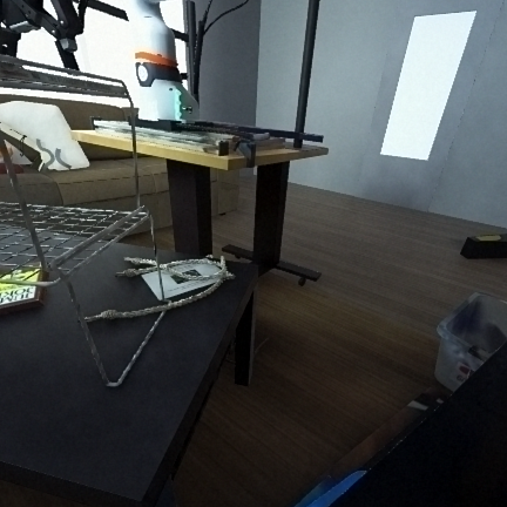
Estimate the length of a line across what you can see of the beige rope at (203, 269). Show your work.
Physical size ≈ 14.6 cm
Edges: (165, 269), (225, 269)
Apparent size = 225 - 165 = 60 px
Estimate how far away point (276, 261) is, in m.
1.540
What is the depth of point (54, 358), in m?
0.428
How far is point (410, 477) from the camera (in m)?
0.240
